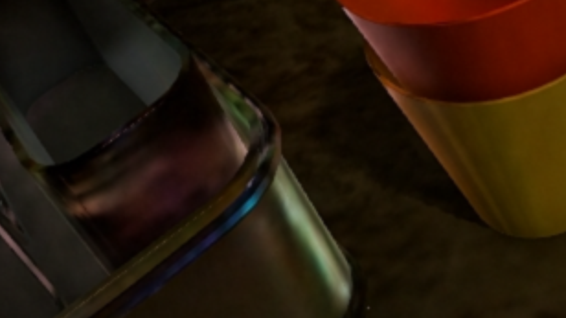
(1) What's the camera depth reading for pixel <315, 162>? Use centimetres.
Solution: 43.3 cm
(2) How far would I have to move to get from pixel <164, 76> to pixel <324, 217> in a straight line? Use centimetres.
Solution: 11.4 cm
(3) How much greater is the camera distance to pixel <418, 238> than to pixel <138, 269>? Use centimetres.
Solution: 12.3 cm
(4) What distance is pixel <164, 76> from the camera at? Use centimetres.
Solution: 32.2 cm
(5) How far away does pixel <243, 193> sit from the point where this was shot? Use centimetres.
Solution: 26.6 cm
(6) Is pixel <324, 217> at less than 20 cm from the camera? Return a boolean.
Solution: false
